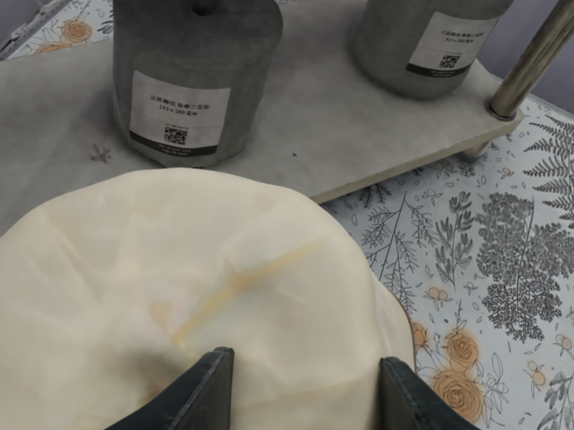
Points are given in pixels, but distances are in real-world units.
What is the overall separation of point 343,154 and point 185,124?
146mm

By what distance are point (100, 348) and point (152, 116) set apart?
32.5 centimetres

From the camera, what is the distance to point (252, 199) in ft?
0.493

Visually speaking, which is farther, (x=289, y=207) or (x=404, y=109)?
(x=404, y=109)

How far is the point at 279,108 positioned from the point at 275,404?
43.8 cm

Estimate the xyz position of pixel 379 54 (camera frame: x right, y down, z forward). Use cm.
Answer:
(7.9, -13.7, 58.1)

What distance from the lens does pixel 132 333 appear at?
0.147 m

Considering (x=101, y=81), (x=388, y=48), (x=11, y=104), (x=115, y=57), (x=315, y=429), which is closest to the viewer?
(x=315, y=429)

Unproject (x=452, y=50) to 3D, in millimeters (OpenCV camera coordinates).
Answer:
(135, -135, 555)

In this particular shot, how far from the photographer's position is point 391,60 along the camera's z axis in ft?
1.888

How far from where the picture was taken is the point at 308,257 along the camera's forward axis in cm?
14.3

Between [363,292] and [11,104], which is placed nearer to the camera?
[363,292]

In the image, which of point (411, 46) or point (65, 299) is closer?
point (65, 299)

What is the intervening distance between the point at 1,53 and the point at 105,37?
95mm

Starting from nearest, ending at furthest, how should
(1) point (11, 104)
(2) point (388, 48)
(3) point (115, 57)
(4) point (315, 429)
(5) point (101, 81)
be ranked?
(4) point (315, 429) < (3) point (115, 57) < (1) point (11, 104) < (5) point (101, 81) < (2) point (388, 48)

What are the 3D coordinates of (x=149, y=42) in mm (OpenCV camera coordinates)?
(-84, -105, 414)

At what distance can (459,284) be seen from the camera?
58.7 cm

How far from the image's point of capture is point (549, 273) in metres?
0.618

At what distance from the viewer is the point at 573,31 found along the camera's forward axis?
0.534 m

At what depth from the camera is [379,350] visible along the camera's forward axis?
14.2 centimetres

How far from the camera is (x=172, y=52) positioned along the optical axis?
414 millimetres

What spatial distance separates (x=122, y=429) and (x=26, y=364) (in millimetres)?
64

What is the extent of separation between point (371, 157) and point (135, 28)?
22.2cm
